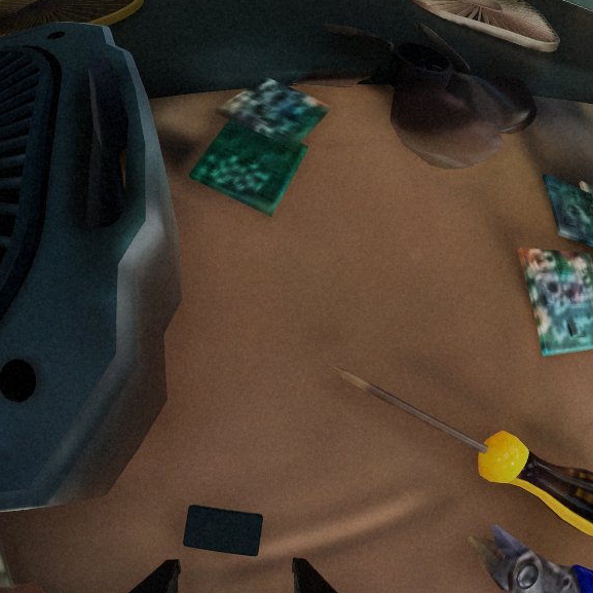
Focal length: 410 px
Looking at the gripper, is the dark propeller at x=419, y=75 off to its left or its right? Answer in a sentence.
Relative to my fingers, the dark propeller is on my right.
How far must I translate sideways so my jaws align with the small dark blue block at x=237, y=538, in cm? Answer in a sentence.
The side offset from the fingertips to the small dark blue block at x=237, y=538 works out to 0.1 cm to the left.
How much lateral travel brings the tool tip in line with the circuit board at x=567, y=292, in cm? Answer in a sentence.
The horizontal offset in the image from the tool tip to the circuit board at x=567, y=292 is 13.6 cm to the right.
I need to line up with point x=87, y=12. How far sideways, in cm? Answer in a sentence.
Centering the tool tip on point x=87, y=12 calls for a sideways translation of 11.6 cm to the left.
